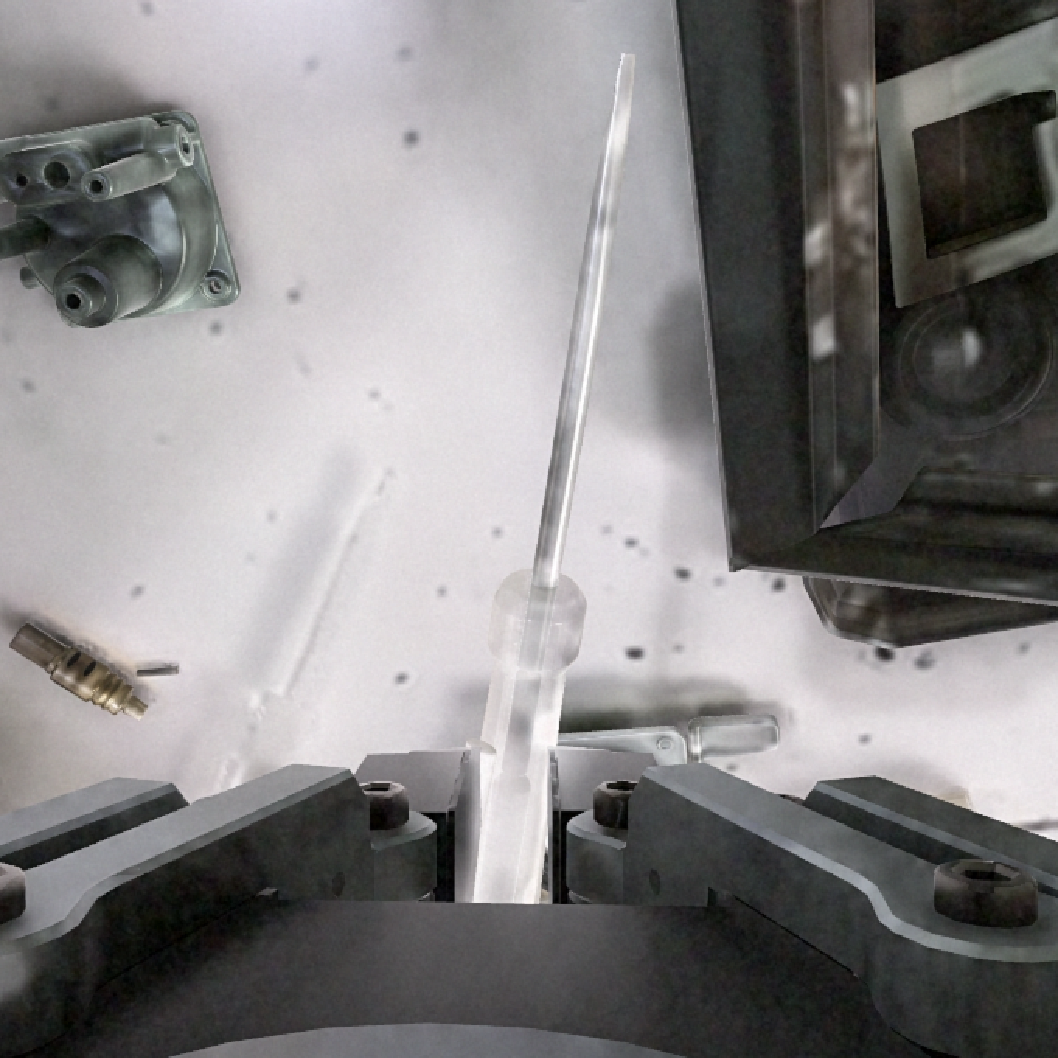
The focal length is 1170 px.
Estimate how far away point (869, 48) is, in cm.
17.5
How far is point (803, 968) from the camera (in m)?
0.070
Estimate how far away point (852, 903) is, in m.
0.066
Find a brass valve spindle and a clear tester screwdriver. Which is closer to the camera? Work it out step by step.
Brass valve spindle: at (72, 668), depth ~ 27.9 cm
Clear tester screwdriver: at (511, 802), depth ~ 16.3 cm
Compare the depths: 16.3 < 27.9
Closer: clear tester screwdriver
